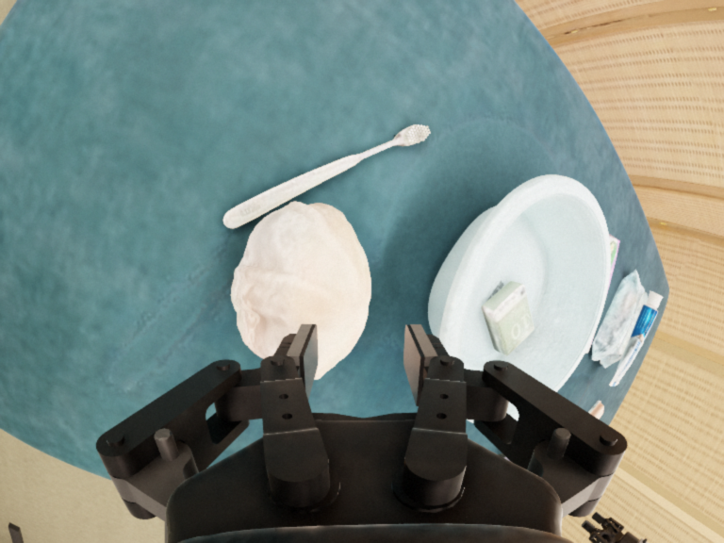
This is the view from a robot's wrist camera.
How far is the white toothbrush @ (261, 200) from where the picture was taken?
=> Looks like 23.9 centimetres.
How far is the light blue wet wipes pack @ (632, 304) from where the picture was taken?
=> Looks like 49.0 centimetres.
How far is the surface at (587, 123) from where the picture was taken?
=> Looks like 37.9 centimetres.
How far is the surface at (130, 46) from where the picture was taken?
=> Looks like 17.2 centimetres.
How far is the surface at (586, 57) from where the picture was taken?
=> Looks like 70.8 centimetres.
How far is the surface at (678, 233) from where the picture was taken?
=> Looks like 97.3 centimetres.
